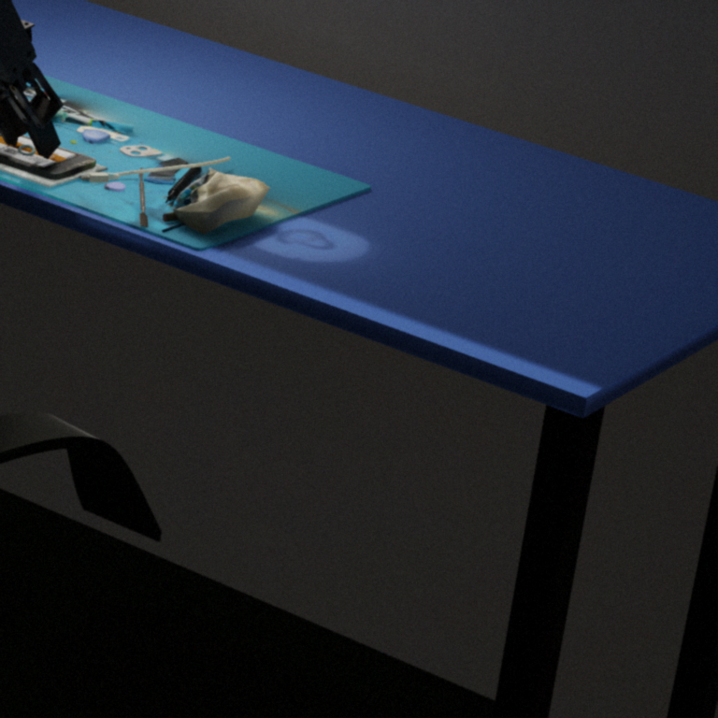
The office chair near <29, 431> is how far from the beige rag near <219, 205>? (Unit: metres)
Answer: 0.31 m
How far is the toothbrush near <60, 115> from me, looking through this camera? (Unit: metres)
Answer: 2.83 m
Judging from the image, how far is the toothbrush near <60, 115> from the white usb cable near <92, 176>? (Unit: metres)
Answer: 0.18 m
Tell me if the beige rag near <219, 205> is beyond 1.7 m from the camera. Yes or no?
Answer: yes
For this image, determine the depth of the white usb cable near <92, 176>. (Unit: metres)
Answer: 2.67 m
